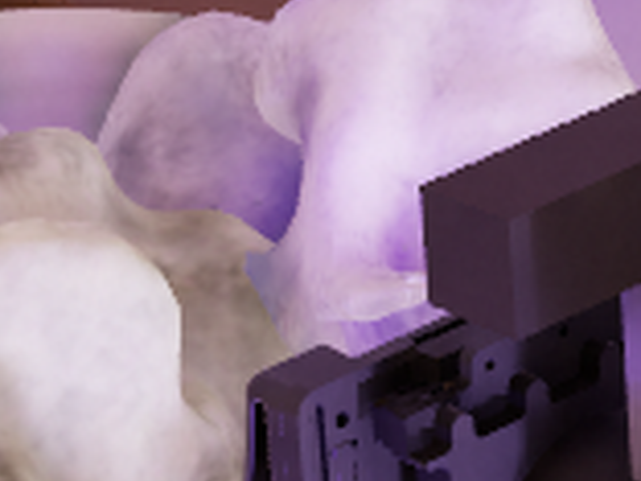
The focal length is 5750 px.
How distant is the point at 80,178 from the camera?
1.406 m

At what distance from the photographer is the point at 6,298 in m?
1.340

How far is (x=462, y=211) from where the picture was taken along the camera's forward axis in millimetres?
1081

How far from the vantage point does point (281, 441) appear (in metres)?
1.125

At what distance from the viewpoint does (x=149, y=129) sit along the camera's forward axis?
1.449m

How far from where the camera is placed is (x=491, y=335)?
3.726 feet

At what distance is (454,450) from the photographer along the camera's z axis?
112.5 cm

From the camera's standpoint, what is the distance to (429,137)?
4.563 ft

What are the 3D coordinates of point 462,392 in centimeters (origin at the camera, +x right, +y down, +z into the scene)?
(2.8, 3.0, 113.0)

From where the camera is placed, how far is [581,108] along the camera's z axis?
1388 millimetres
